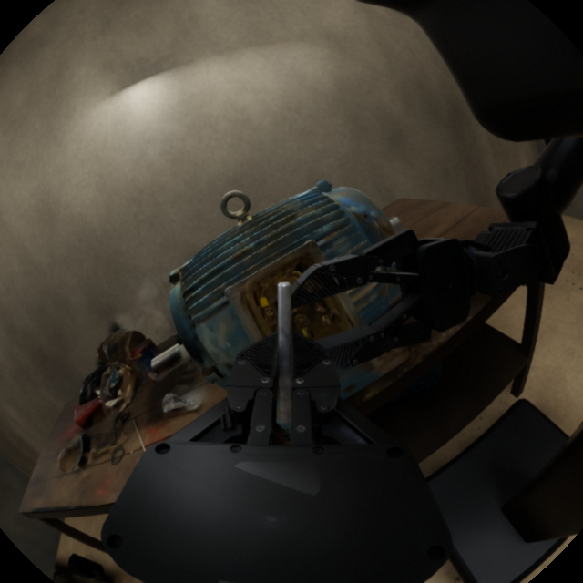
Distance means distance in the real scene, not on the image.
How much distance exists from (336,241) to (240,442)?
12.64 inches

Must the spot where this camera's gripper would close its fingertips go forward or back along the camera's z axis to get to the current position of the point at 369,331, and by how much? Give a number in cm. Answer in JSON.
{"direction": "forward", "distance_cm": 2.5}

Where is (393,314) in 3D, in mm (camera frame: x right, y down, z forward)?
(93, 21, 222)

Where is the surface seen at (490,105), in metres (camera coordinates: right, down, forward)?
(0.143, -0.134, 0.111)

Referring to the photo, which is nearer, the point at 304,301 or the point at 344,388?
the point at 304,301

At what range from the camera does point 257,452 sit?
6.4 centimetres

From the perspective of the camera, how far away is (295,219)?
0.372m

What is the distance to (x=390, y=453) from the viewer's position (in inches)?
2.51

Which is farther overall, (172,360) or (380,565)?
(172,360)

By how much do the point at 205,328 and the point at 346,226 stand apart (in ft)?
0.844

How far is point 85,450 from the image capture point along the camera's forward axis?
21.13 inches

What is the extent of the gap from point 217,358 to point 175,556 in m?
0.348

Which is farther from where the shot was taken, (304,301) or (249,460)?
(304,301)

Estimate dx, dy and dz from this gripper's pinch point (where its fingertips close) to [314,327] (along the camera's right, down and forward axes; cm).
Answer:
(3.7, 0.8, 17.3)

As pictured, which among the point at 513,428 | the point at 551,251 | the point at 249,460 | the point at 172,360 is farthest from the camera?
the point at 513,428

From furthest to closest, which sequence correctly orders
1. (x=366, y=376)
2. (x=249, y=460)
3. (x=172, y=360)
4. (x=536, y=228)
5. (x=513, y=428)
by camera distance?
(x=513, y=428), (x=172, y=360), (x=366, y=376), (x=536, y=228), (x=249, y=460)

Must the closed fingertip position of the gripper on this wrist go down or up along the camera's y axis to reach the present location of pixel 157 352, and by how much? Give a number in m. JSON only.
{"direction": "down", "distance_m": 0.164}

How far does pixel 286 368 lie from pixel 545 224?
1.072 feet

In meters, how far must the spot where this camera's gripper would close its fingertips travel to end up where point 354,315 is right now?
0.145

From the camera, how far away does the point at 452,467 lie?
0.620m

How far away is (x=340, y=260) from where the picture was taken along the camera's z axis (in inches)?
7.84

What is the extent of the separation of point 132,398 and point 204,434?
889mm

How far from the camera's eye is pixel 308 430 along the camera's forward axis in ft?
0.298

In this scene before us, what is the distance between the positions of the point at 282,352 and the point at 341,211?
10.86 inches

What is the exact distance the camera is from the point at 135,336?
861mm

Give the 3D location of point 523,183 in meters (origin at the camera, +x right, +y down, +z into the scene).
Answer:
(0.273, -0.127, 0.198)

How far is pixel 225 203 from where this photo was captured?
1.382ft
